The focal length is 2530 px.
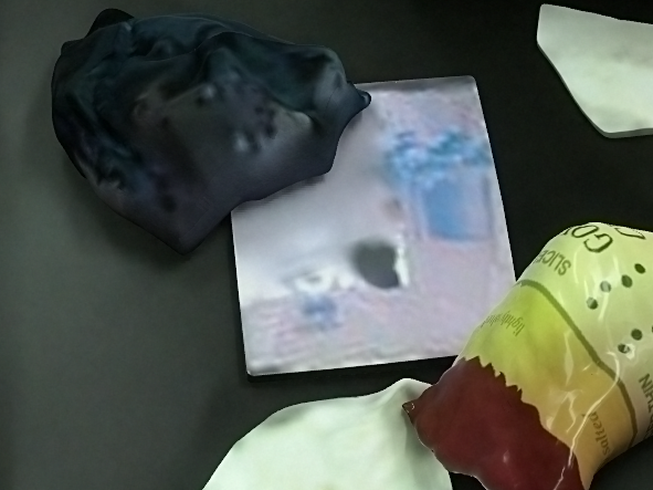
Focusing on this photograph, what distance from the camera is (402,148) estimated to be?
2041 millimetres

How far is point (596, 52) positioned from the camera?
83.15 inches

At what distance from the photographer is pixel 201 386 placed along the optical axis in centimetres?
190.8

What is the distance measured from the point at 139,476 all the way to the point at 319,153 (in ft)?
0.985

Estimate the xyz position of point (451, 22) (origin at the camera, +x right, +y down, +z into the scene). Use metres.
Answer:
(0.106, -0.189, 2.145)

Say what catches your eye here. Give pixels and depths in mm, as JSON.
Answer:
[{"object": "dark blue cloth", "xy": [183, 134], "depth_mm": 1940}]

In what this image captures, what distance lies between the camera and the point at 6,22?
2.147 metres

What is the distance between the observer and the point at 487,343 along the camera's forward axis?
6.015 ft

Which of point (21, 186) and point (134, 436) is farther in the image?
point (21, 186)

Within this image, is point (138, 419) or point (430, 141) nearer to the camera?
point (138, 419)

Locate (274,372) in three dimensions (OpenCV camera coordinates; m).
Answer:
(-0.039, 0.096, 1.900)

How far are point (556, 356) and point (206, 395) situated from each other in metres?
0.280

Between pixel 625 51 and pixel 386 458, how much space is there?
1.510 feet

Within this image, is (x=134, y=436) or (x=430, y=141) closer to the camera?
(x=134, y=436)

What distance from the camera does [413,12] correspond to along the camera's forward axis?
2152 millimetres

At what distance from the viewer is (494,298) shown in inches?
76.47

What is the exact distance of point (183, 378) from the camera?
1.913 metres

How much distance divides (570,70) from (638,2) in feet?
0.351
